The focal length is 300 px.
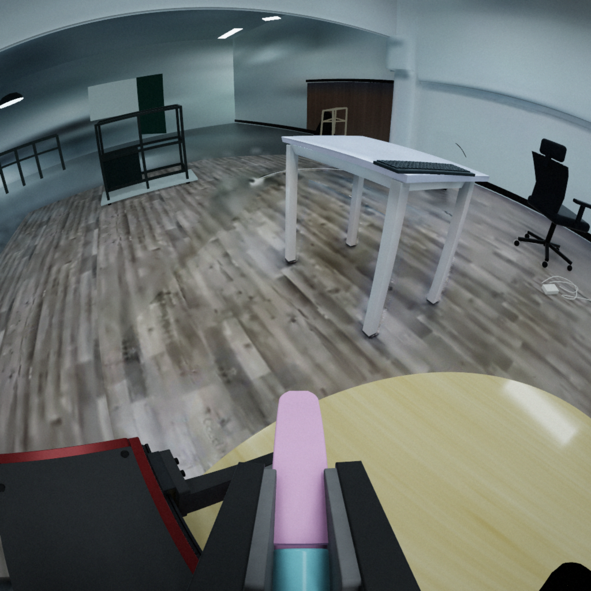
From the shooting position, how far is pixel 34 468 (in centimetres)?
8.4

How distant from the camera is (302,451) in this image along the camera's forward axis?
0.242 feet

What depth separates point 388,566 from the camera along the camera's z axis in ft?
0.105

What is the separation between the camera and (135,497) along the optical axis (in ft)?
0.326

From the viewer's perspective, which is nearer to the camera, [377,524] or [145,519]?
[377,524]

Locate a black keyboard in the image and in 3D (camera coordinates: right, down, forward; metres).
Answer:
[419, 169], at (0.423, -0.429, 0.900)

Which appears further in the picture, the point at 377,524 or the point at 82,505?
the point at 82,505

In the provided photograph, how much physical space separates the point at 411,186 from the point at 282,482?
110.7 cm

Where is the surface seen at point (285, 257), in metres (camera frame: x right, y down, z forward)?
(-0.064, -0.239, 1.891)

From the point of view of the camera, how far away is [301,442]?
7.7 centimetres

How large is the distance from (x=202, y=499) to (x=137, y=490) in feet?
0.130

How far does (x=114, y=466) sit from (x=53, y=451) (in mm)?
33

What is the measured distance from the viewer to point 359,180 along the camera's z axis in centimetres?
176.1

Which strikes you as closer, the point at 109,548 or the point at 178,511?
the point at 109,548

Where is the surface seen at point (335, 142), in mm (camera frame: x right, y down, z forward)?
(199, -759, 1348)

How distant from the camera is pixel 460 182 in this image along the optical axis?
1.115 meters

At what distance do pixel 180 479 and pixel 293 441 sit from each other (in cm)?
8.6

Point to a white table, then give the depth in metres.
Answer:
[355, 156], 1.041 metres

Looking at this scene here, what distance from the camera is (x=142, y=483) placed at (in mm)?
107
